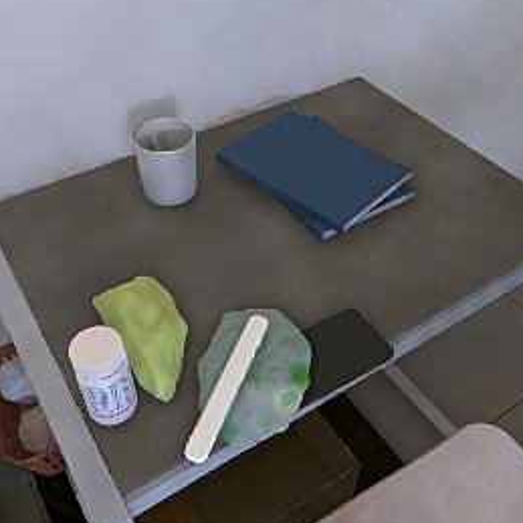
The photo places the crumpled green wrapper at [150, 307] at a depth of 593mm.
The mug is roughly 69mm across.
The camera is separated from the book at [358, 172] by 763mm.
